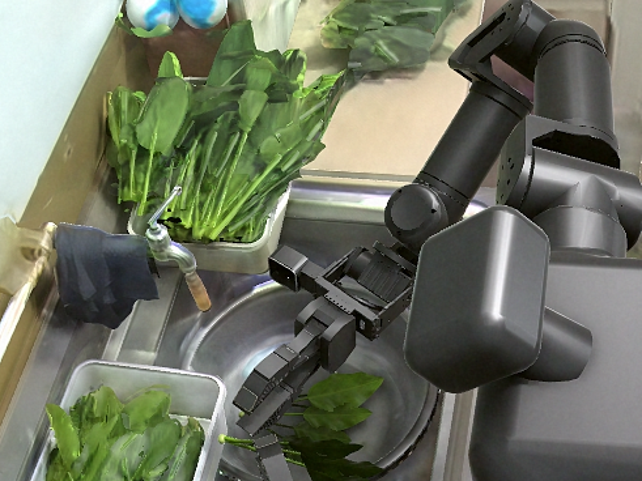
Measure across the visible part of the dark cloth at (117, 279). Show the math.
Real span ≈ 13.4 cm
Endpoints: (53, 270), (156, 286)
Span in pixels = √((156 - 53)² + (286 - 270)²) = 104 px
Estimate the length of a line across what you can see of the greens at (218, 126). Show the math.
Real span ≈ 23.5 cm
Endpoints: (155, 84), (296, 178)
Span in pixels = √((296 - 155)² + (178 - 84)²) = 169 px
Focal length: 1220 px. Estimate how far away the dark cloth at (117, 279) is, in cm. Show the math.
Distance from the camera = focal length · real span / span in pixels = 1220 · 13.4 / 104 = 157.2 cm
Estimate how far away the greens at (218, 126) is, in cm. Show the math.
Distance from the camera = focal length · real span / span in pixels = 1220 · 23.5 / 169 = 169.6 cm
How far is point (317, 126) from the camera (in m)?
1.697
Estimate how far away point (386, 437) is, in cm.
182.9
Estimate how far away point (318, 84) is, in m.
1.848
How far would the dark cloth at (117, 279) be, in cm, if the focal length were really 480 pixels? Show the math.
Distance from the camera = focal length · real span / span in pixels = 480 · 13.4 / 104 = 61.8 cm
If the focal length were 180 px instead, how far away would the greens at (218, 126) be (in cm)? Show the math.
Distance from the camera = focal length · real span / span in pixels = 180 · 23.5 / 169 = 25.0 cm
